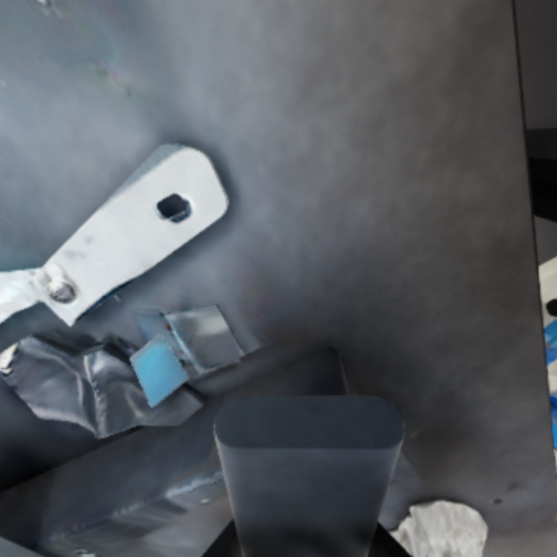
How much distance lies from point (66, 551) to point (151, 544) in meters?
0.048

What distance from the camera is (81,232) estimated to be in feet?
0.432

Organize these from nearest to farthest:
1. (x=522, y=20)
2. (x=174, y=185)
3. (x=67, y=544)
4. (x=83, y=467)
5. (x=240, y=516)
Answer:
(x=240, y=516), (x=174, y=185), (x=67, y=544), (x=83, y=467), (x=522, y=20)

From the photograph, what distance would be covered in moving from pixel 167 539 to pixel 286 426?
0.432 ft

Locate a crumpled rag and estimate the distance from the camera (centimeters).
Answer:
(435, 522), 20.3 centimeters

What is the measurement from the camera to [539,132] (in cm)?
60.8

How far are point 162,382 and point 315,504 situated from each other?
9.6 cm

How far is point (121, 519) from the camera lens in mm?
136

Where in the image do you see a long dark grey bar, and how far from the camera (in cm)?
[322, 464], 7.0 cm

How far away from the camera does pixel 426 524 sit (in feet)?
0.666

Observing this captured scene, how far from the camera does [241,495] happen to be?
7.9cm

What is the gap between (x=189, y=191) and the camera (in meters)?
0.123

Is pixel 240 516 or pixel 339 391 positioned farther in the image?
pixel 339 391

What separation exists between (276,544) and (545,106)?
0.938 meters

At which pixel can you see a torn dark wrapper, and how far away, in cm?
(86, 397), 16.8 cm

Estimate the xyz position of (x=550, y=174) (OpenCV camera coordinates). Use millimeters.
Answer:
(486, -174, 530)

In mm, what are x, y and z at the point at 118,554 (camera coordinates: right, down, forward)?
(-85, 151, 150)

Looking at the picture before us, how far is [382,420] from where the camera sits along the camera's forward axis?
0.243 ft

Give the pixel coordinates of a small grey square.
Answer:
(223, 347)

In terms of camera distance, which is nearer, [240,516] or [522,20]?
[240,516]

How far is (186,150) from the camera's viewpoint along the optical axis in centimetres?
11.8
